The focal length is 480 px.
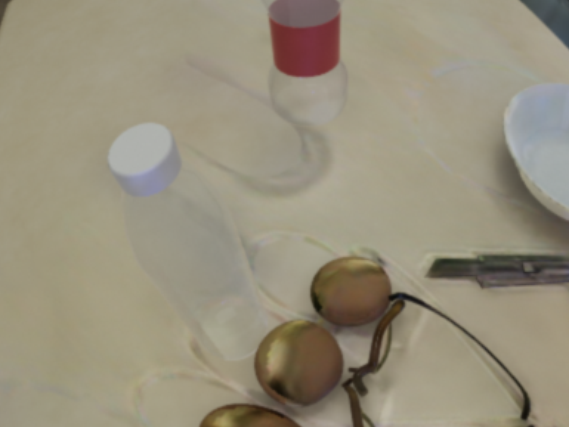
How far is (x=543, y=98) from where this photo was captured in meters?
0.431

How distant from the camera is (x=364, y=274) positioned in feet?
1.115

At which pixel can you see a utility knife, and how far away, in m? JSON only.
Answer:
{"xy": [519, 269], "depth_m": 0.370}

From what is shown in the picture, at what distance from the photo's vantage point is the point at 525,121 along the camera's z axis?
0.431 meters

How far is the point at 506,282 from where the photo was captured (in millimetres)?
363

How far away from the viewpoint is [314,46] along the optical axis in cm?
40.1

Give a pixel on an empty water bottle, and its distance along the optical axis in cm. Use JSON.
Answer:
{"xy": [154, 175], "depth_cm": 19.1}

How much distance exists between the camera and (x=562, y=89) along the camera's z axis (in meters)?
0.428

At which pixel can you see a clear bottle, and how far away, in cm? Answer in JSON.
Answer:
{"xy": [306, 11], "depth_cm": 36.3}

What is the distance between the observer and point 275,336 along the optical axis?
0.319 metres
